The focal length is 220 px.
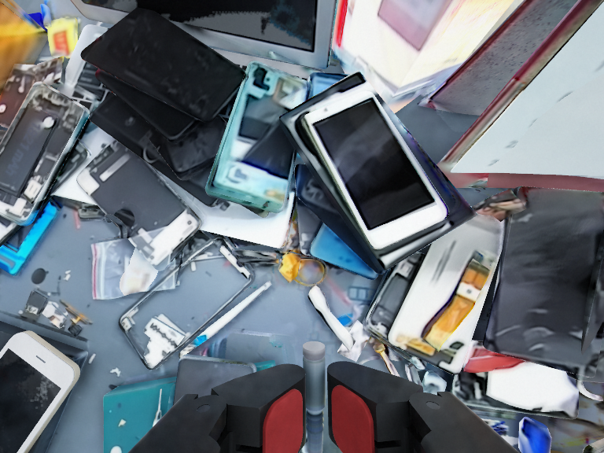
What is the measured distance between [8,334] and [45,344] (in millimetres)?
45

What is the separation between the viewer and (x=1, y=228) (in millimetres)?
243

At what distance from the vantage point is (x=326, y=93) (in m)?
0.228

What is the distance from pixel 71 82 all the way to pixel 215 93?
0.664 ft

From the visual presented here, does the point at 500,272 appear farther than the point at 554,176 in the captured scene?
No

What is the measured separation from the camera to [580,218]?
0.208 m

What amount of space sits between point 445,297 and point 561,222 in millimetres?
130

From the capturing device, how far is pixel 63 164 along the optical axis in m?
0.247

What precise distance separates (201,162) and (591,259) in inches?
15.36

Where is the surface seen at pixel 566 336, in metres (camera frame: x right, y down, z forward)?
(0.240, 0.099, 0.196)

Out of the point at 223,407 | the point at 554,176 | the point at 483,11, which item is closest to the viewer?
the point at 223,407

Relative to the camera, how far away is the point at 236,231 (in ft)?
0.789

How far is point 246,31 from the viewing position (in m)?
0.242

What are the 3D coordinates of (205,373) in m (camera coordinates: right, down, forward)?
(-0.089, 0.135, 0.199)

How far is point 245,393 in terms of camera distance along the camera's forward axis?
4.76 inches

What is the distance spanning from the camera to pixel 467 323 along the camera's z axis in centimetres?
21.3
